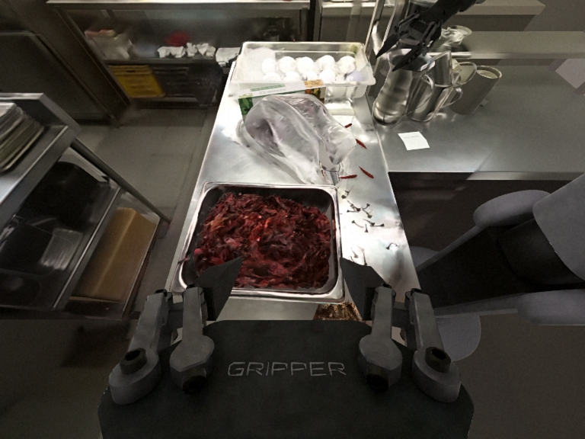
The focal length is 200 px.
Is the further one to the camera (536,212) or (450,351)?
(450,351)

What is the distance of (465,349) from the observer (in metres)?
0.892

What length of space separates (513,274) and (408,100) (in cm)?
57.7

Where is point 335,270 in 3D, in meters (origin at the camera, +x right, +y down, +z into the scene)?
(0.085, 0.102, 0.392)

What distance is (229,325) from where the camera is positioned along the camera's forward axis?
0.239 ft

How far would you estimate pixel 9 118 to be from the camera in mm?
665

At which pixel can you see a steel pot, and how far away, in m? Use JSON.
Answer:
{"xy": [407, 80], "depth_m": 0.605}

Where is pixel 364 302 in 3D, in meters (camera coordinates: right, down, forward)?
(0.038, 0.044, 0.104)

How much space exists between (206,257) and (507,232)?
665mm

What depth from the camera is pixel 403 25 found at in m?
0.494

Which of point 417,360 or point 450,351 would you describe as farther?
point 450,351

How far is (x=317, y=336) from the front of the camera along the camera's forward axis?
6.8 cm

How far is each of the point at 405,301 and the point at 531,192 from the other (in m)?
0.595

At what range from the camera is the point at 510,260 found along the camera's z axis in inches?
17.09

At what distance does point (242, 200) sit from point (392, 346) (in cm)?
44.6

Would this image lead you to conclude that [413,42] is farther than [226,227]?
Yes

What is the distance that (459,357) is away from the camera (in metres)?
0.890

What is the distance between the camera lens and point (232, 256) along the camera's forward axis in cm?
41.3
